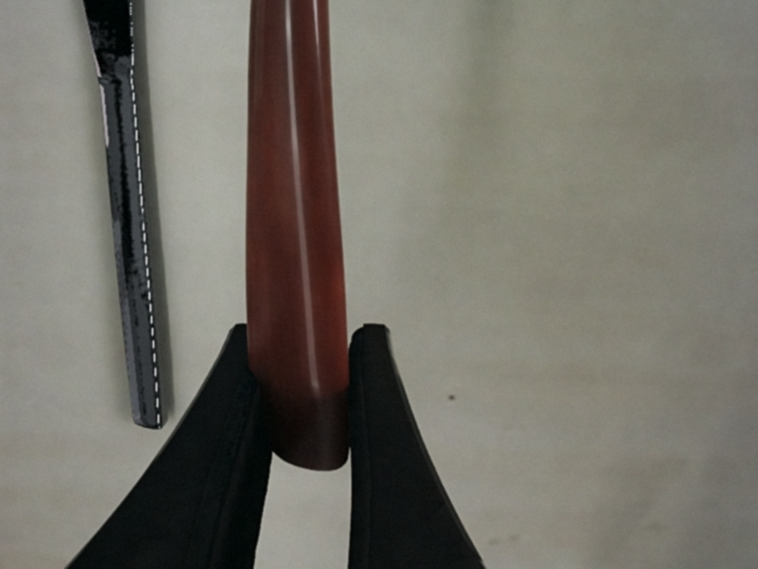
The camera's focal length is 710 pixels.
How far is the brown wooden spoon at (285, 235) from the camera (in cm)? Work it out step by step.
True span: about 1.3 cm
Edges: (244, 237), (342, 233)
Span in pixels = sqrt((342 - 244)^2 + (237 - 233)^2) = 98 px
Depth = focal length * true span / span in pixels = 710 * 1.3 / 98 = 9.4 cm
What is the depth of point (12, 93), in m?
0.18
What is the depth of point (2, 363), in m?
0.22
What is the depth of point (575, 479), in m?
0.23
